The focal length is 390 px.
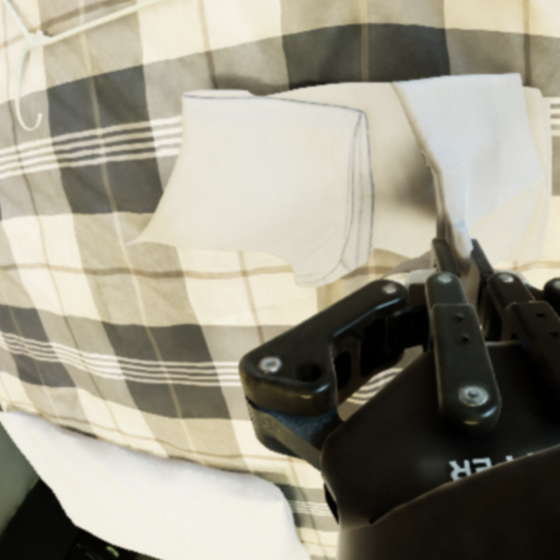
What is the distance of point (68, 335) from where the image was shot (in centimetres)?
55.8

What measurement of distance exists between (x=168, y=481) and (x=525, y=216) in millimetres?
635

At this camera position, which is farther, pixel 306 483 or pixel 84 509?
pixel 84 509

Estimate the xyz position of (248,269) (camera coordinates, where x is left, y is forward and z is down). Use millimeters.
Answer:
(34, 426, -11)

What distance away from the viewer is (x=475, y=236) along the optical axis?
0.828ft

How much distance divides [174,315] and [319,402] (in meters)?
0.427

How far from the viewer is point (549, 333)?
0.077 metres

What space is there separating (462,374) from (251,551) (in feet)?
2.350

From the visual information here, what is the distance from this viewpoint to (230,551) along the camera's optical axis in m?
0.615

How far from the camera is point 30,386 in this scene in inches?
25.55

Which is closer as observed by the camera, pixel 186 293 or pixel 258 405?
pixel 258 405

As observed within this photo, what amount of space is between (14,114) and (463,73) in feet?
1.773

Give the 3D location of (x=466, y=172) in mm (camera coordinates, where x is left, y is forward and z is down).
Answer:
(-86, 161, -49)

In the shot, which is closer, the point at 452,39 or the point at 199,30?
the point at 452,39

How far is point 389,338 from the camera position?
11.7 centimetres

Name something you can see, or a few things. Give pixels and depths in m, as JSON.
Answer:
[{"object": "white pillow", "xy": [128, 513], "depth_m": 0.642}, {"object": "folded cloth", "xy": [462, 130], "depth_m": 0.166}, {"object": "white clothes hanger", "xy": [30, 38], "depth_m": 0.347}]

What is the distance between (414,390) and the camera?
0.262 ft

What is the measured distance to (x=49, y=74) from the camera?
0.378 meters
